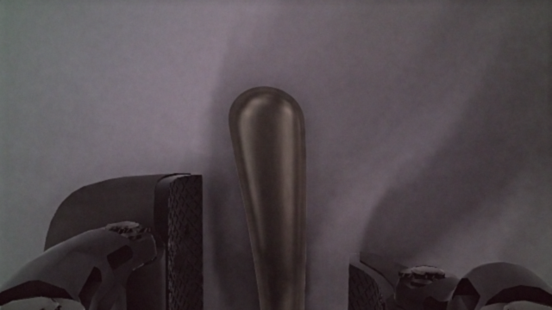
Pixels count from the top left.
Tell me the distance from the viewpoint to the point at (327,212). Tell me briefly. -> Maybe 0.124 metres.
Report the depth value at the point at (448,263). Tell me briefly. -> Close to 0.127 metres.
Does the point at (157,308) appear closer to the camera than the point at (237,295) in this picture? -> yes
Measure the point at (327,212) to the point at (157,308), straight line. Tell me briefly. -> I get 0.062 metres.
